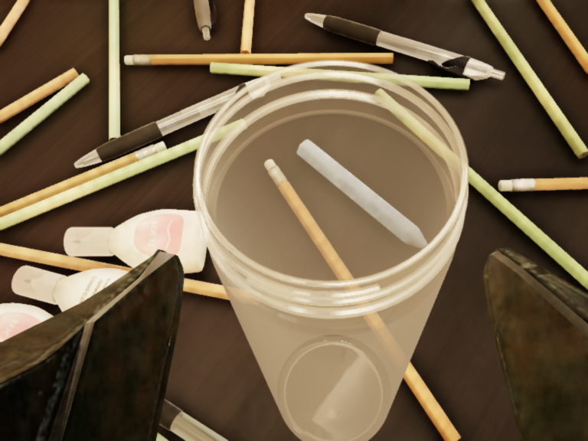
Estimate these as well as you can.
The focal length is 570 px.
| camera-to-tan pencil at (294,57) distance | 38.8 cm |
| the point at (179,57) depth value | 39.4 cm |
| the clear plastic jar at (336,246) observed depth | 20.5 cm |
| depth reading for the green pencil at (511,212) | 31.9 cm |
